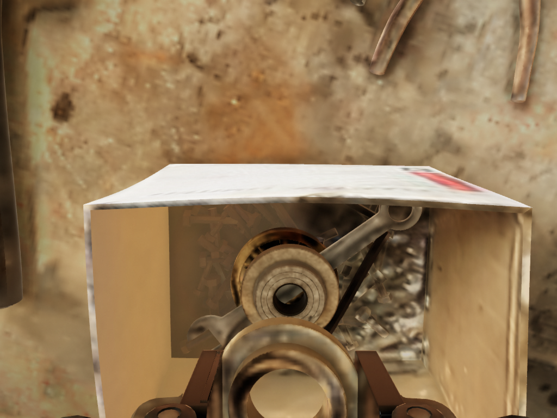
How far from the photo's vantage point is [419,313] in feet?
1.006

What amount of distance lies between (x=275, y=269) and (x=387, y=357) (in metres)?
0.112

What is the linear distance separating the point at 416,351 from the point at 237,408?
207 millimetres

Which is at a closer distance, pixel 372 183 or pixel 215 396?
pixel 215 396

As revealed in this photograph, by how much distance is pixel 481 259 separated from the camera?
0.210 m

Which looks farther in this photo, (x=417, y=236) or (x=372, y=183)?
(x=417, y=236)

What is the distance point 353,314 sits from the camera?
30.8 centimetres

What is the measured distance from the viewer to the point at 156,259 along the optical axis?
10.77 inches

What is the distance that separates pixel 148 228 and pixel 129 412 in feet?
0.308

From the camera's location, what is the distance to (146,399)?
255 mm

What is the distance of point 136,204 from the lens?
0.176 meters

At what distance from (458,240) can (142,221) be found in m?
0.166

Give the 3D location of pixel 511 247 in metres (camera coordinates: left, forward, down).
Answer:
(-0.090, 0.179, 0.015)

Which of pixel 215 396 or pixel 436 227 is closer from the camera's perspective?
pixel 215 396

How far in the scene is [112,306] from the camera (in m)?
0.208

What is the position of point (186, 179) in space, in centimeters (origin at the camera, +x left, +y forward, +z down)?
(5.0, 25.3, -1.6)

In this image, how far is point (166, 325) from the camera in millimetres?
298
